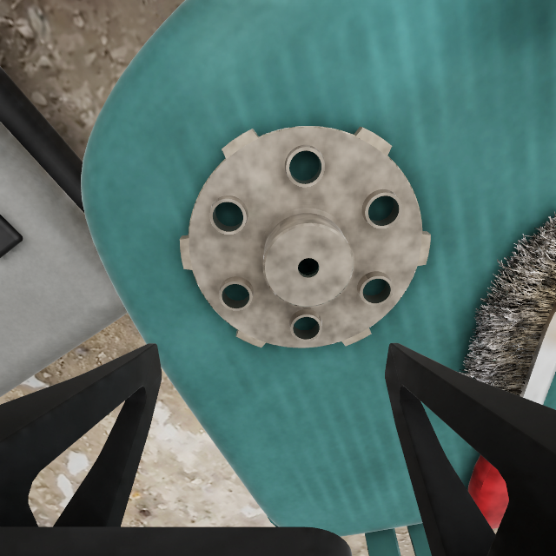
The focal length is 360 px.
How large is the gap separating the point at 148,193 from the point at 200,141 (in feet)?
0.121

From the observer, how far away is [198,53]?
0.514 feet

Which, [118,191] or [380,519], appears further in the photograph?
[380,519]

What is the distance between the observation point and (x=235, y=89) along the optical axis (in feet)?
0.533

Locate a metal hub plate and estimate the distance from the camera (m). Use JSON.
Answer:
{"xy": [341, 199], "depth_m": 0.178}

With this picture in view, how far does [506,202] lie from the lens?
0.186m

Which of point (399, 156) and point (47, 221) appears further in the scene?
point (47, 221)

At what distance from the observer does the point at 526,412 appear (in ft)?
0.217

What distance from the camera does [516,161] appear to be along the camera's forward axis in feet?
0.580

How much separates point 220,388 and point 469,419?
0.183 m

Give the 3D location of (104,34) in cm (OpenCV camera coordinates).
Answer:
(-23.1, -32.5, 48.6)

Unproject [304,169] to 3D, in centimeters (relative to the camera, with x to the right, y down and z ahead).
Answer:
(1.3, -5.3, 17.7)

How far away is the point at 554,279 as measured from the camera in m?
0.191

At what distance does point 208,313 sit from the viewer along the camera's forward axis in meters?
0.211

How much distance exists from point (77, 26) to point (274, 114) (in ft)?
1.589

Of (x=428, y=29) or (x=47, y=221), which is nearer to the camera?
(x=428, y=29)

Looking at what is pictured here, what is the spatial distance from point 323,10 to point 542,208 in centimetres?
14.3

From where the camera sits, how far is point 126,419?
0.105 metres
